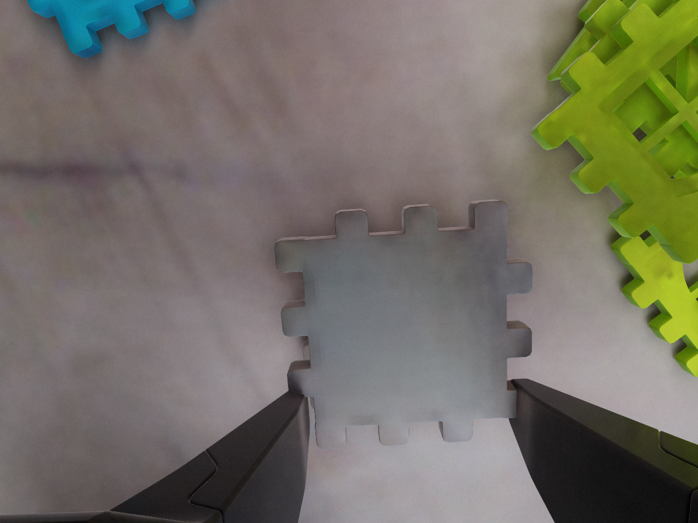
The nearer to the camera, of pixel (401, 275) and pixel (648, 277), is pixel (401, 275).
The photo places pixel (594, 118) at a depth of 4 inches.
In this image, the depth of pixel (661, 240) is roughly 4 inches.
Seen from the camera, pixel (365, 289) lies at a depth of 4 inches.
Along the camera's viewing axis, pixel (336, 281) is 4 inches out.
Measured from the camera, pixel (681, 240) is 4 inches away.
